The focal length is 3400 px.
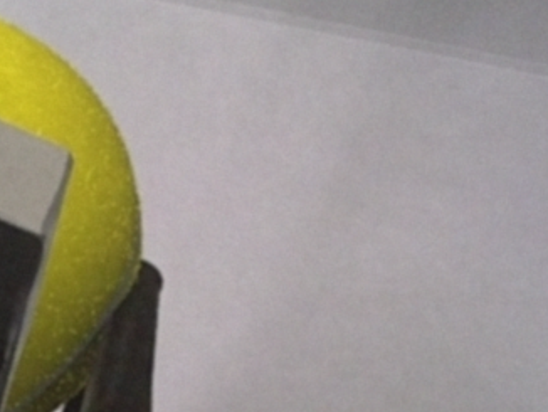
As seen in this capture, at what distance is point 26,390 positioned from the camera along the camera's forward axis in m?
0.471

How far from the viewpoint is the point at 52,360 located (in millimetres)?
471

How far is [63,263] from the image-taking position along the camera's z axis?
46.5 cm

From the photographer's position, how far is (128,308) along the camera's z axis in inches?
18.88

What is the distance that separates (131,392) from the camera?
1.526 feet

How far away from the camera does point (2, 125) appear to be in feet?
1.260

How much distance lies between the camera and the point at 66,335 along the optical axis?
0.470 metres

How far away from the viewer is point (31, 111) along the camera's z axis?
0.467 meters
